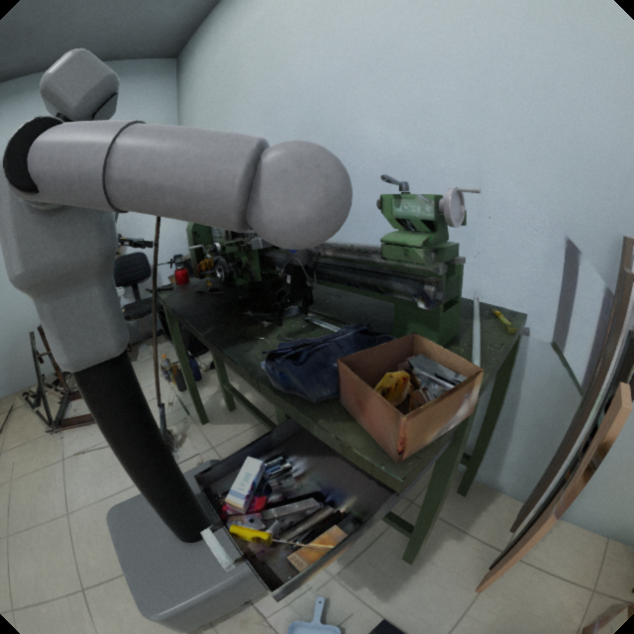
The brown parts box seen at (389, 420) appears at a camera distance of 12.8 in.
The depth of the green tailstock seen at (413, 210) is 21.6 in.
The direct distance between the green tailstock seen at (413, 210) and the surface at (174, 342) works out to 47.3 in.
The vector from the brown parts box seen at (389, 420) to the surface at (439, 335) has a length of 11.2 in.
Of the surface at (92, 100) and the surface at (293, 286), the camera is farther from the surface at (293, 286).
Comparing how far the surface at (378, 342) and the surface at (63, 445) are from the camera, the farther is the surface at (63, 445).
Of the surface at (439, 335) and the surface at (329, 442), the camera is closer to the surface at (329, 442).
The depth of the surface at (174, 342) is 51.6 in.
